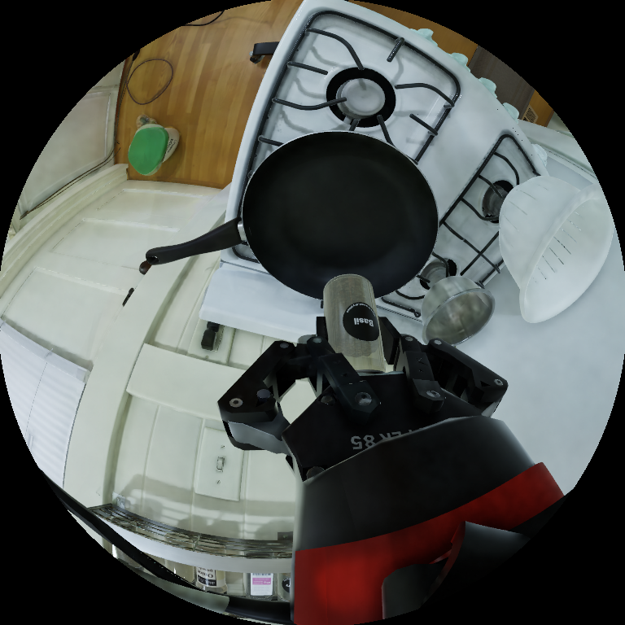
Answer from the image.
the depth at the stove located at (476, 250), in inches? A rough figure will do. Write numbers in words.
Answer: thirteen inches
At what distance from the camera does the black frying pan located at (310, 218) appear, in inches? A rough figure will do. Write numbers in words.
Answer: twelve inches
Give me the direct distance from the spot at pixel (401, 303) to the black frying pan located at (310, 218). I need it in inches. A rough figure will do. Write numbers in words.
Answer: thirteen inches
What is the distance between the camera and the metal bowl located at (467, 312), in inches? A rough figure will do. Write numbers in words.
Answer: sixteen inches
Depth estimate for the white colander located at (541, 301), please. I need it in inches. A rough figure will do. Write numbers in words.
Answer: nine inches
